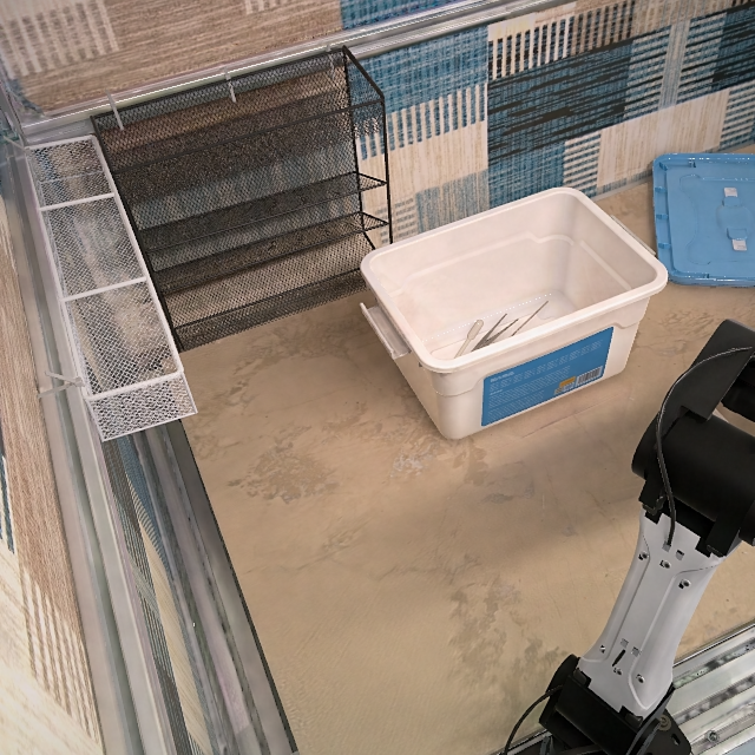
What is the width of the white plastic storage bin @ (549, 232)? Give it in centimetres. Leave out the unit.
35.1
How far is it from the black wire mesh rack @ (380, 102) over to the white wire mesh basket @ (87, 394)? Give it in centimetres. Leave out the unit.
50.1
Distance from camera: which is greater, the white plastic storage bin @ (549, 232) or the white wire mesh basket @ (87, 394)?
white plastic storage bin
